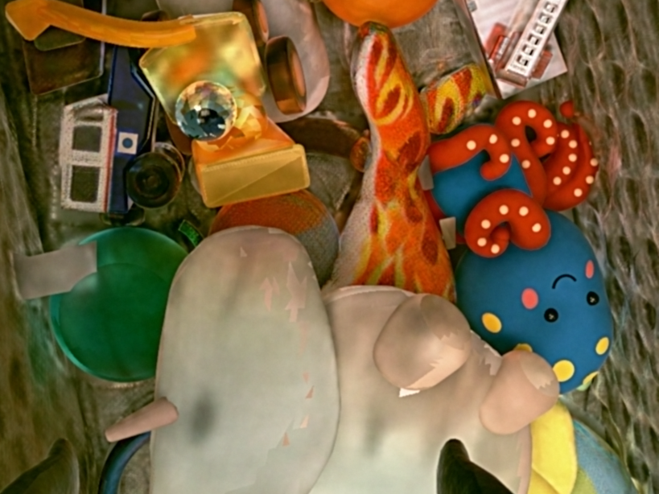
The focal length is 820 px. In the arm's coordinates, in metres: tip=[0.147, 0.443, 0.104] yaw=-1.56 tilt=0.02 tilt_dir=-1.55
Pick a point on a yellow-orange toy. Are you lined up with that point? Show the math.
Yellow-orange toy: at (232, 162)
Spot straight below the gripper: (241, 277)
Gap right in the image ≈ -0.004 m
Gap up in the image ≈ 0.043 m
Image right, in the arm's axes = (cos(yaw), sin(yaw)) = (cos(-1.56), sin(-1.56)) = (0.011, -1.000)
Image up, in the arm's axes = (-sin(yaw), cos(yaw)) = (1.000, 0.011)
Move = gap right × image right + gap up × image up = -0.004 × (0.011, -1.000) + 0.043 × (1.000, 0.011) = (0.043, 0.004) m
Goal = tip + move = (0.147, 0.443) + (0.043, 0.004) = (0.190, 0.447) m
Distance to move = √(0.043² + 0.004²) = 0.043 m
Lined up (within 0.02 m)? 0.043 ≥ 0.02, so no
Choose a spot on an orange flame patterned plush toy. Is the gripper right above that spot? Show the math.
Orange flame patterned plush toy: at (385, 233)
Spot straight below the gripper: (241, 277)
Gap right in the image ≈ 0.082 m
Gap up in the image ≈ -0.006 m (as if seen from straight overhead; perspective puts the point's pixel above the landing spot)
Image right, in the arm's axes = (cos(yaw), sin(yaw)) = (cos(-1.56), sin(-1.56)) = (0.011, -1.000)
Image up, in the arm's axes = (-sin(yaw), cos(yaw)) = (1.000, 0.011)
Move = gap right × image right + gap up × image up = 0.082 × (0.011, -1.000) + (-0.006) × (1.000, 0.011) = (-0.005, -0.082) m
Goal = tip + move = (0.147, 0.443) + (-0.005, -0.082) = (0.142, 0.361) m
Distance to move = √((-0.005)² + (-0.082)²) = 0.082 m
Lined up (within 0.02 m)? 0.082 ≥ 0.02, so no
